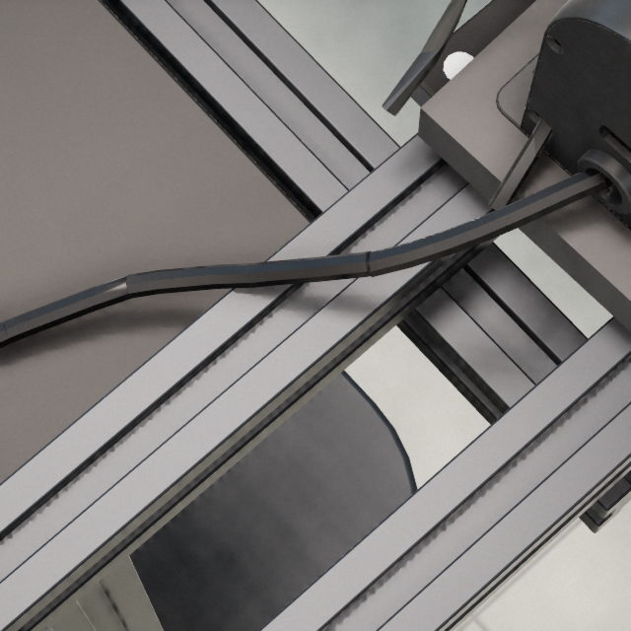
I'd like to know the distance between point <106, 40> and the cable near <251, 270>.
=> 10 cm
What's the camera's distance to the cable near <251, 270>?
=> 55 cm
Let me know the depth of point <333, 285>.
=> 57 cm
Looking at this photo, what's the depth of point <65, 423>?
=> 57 cm
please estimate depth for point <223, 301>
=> 56 cm
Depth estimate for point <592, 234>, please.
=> 53 cm
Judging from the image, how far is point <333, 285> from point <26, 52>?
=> 12 cm
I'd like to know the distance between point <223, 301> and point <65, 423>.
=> 6 cm
